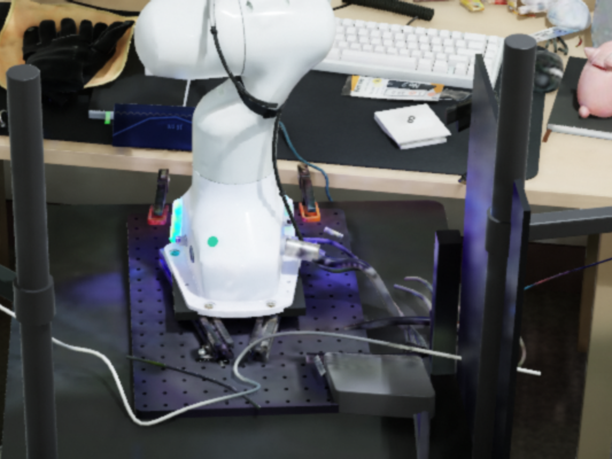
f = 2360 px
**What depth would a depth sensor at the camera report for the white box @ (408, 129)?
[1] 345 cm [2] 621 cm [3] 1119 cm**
1

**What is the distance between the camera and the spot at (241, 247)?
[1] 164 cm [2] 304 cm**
2

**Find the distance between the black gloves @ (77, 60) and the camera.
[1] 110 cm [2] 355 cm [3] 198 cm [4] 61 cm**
2

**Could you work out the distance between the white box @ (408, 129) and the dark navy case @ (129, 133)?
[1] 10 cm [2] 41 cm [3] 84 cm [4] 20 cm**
2

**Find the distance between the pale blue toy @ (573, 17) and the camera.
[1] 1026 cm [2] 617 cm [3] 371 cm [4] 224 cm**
3

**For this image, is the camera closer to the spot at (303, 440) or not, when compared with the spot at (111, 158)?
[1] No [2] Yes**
2

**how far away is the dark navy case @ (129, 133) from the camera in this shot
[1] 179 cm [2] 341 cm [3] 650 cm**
2

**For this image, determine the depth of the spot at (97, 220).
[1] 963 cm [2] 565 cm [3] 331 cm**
3

